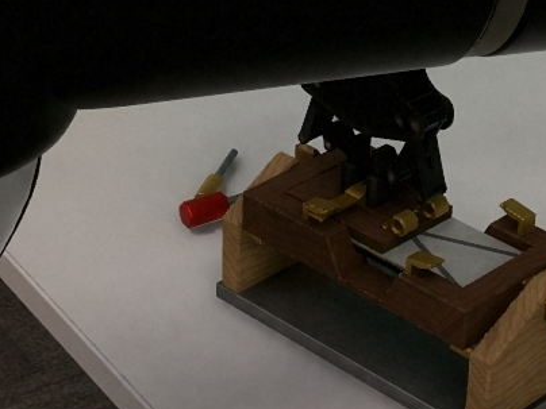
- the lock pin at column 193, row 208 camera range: 115.2 centimeters
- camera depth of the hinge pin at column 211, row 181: 118.8 centimeters
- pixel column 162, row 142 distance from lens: 125.0 centimeters
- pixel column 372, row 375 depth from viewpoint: 102.0 centimeters
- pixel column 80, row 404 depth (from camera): 224.4 centimeters
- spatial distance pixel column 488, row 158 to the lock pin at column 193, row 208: 20.8 centimeters
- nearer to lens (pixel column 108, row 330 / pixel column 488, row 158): pixel column 108, row 330
